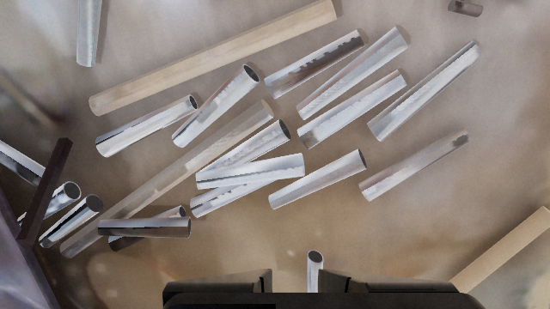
Prompt: I need the actual distance from the silver metal tube @ <372, 94> to the spot at <225, 111>, not the on-screen one.
Response: 5.1cm

Prompt: From this vantage point, how far off is the long wooden rod @ <158, 82>?
Response: 14.0cm

Prompt: Please tell me the depth of the spot at <235, 125> as seen from the camera.
Response: 14.7cm

Prompt: Range to the silver metal tube @ <372, 94>?
Response: 14.0cm

Prompt: What's the 3D distance the spot at <541, 217> to the long wooden rod @ <158, 82>?
Response: 15.0cm

Prompt: Tell me how far into the scene the spot at <81, 45> sits, measured from the camera.
Response: 13.8cm

